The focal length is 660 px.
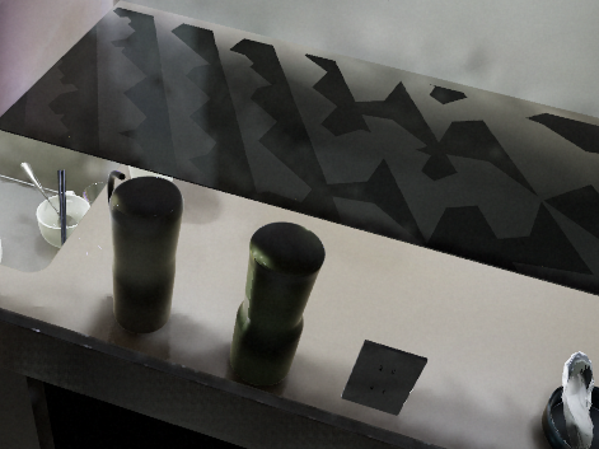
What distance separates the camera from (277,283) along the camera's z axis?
0.84 meters

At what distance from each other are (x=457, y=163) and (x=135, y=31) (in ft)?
1.41

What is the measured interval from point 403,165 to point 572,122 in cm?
26.2

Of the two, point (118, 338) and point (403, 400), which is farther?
point (118, 338)

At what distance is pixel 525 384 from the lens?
109.7cm

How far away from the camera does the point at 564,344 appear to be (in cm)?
118.0

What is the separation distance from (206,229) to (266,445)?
446 millimetres

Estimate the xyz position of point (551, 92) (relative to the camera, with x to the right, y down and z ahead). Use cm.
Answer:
(30.8, -16.3, 85.4)

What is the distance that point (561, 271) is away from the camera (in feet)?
2.09

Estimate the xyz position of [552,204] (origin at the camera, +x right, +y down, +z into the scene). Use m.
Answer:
(0.260, -0.020, 0.712)

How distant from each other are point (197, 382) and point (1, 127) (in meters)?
0.41

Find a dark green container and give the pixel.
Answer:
(265, 310)

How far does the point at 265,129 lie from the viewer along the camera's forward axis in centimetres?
72.4

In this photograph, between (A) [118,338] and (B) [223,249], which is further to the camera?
(B) [223,249]

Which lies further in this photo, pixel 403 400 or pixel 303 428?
pixel 303 428

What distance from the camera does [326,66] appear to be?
2.777 ft

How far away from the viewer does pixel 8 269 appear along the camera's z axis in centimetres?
106.5

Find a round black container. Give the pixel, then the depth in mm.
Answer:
(598, 421), 1059 mm

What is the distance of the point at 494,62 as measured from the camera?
0.84m
